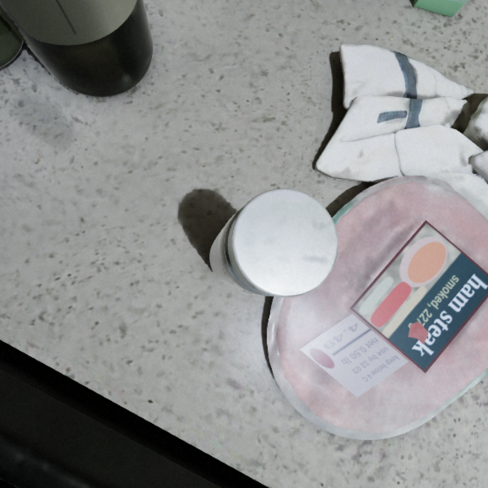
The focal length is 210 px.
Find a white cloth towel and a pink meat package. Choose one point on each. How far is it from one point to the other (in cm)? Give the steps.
White cloth towel: pixel (366, 146), depth ≈ 18.3 cm
Pink meat package: pixel (431, 316), depth ≈ 16.8 cm
Offset in the image plane ≈ 14.7 cm
Depth offset = 18.3 - 16.8 = 1.5 cm
Total distance = √(offset in the image plane² + depth offset²) = √(14.7² + 1.5²) = 14.8 cm
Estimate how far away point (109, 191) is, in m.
0.176
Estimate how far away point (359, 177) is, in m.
0.186
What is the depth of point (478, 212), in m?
0.174
